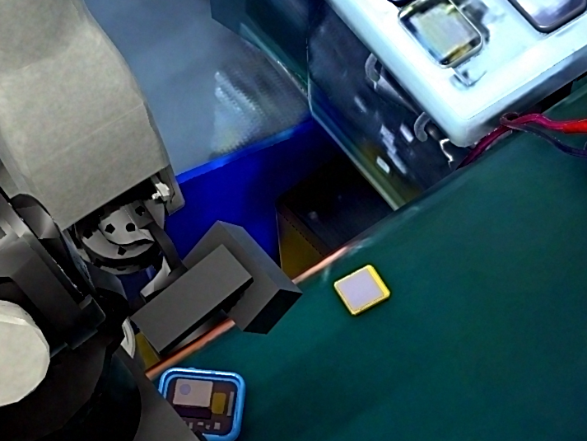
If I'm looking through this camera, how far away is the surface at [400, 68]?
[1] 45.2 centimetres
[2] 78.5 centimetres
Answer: 2
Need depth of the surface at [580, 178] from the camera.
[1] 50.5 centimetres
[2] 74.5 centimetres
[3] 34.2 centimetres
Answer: 2
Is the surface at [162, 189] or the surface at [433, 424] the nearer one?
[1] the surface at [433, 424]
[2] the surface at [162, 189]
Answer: 1
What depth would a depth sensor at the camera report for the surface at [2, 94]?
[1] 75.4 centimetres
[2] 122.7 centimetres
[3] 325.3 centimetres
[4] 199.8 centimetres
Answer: 1
